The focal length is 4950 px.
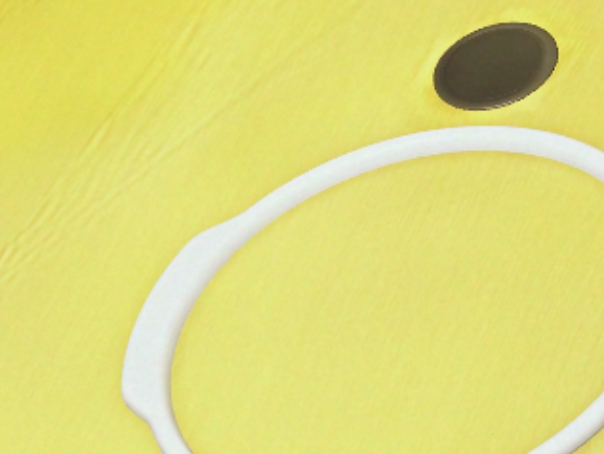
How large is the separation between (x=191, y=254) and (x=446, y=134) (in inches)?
4.86

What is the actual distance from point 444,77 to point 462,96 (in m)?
0.018

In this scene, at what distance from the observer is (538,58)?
2.194 meters

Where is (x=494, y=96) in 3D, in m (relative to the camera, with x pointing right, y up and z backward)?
(0.085, 0.058, -2.184)

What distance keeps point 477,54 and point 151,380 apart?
226 millimetres

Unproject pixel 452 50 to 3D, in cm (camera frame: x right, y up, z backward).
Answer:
(6.7, 7.9, -221.6)

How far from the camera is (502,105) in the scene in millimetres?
2180

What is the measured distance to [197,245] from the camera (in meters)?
2.162

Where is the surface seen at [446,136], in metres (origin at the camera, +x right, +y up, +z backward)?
(0.063, 0.040, -2.167)

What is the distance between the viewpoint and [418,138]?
2.171m

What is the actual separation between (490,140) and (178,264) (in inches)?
5.76

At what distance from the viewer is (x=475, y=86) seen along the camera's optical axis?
2193 millimetres

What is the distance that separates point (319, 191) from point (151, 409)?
0.143 metres

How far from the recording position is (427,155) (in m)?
2.171

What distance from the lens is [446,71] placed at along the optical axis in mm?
2207

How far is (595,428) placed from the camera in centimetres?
200.9

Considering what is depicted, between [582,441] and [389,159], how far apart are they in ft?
0.712

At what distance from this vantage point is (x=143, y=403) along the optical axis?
2096 millimetres
